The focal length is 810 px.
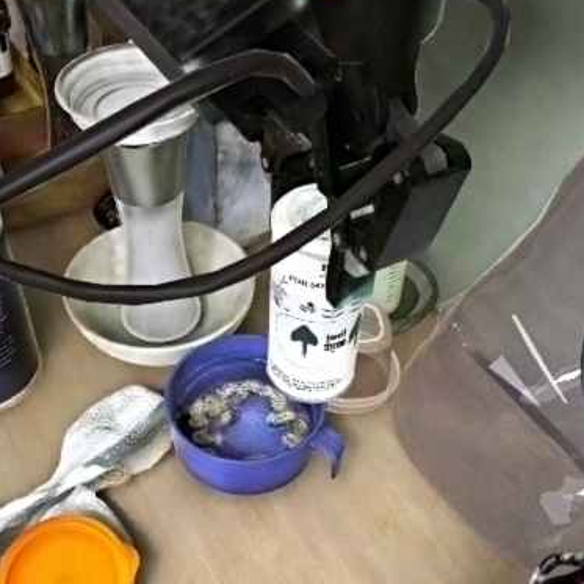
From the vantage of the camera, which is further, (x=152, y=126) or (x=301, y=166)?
(x=152, y=126)

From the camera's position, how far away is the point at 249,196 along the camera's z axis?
2.201 feet

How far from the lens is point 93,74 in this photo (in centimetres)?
51.5

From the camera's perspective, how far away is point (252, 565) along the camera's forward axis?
0.495 metres

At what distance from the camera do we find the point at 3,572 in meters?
0.447

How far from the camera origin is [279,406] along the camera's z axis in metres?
0.571

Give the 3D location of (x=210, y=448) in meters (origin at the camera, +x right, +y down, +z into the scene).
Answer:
(-0.056, 0.108, 0.550)

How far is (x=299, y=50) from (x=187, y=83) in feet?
0.156

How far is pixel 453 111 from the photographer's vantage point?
17.9 cm

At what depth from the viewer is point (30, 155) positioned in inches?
30.55

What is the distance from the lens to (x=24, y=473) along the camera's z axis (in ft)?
1.749

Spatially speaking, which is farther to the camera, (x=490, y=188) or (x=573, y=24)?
(x=490, y=188)

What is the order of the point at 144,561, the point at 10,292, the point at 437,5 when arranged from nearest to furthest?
the point at 437,5 < the point at 144,561 < the point at 10,292

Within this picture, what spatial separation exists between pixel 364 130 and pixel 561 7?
0.739 feet

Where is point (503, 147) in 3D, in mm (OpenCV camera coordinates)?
(136, -93, 537)

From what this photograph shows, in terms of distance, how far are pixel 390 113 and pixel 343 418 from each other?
1.070ft

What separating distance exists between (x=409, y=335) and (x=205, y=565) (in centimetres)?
24.8
